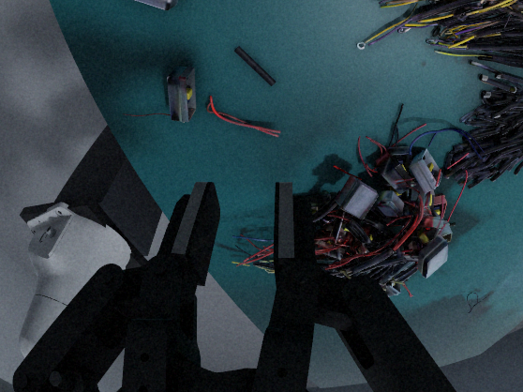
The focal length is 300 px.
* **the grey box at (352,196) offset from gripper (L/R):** right: 7.8 cm
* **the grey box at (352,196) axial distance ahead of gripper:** 12.3 cm
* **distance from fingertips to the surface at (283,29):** 18.2 cm
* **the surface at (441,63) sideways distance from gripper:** right: 16.7 cm
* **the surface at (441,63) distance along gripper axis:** 18.4 cm
